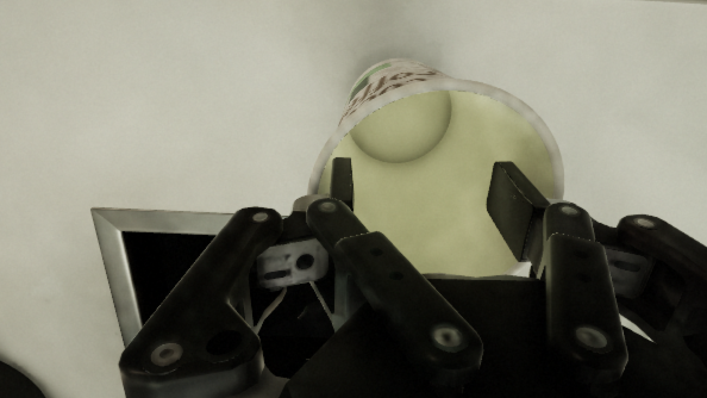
Q: What's the depth of the surface at (431, 156) in this frame in centimeters?
A: 24.8
Q: Can you tell me which is farther away, the surface at (132, 262) or the surface at (313, 30)?
A: surface at (132, 262)
Q: Estimate depth: the surface at (535, 279). In centimeters, please.
A: 10.3
Q: Say how far the surface at (313, 30) is from the surface at (338, 285). In centimeters, please.
A: 18.5
Q: Quick sanity check: the surface at (280, 323) more than 30 cm out from the camera?
A: yes
Q: What distance is there between the surface at (280, 323) and the surface at (535, 279) in centimeters?
A: 41.3
Q: Tell me: the surface at (338, 285) or the surface at (668, 18), which is nearer the camera?
A: surface at (338, 285)
Q: How far does the surface at (132, 262) sit from the surface at (431, 156) in centimeters?
A: 24.0
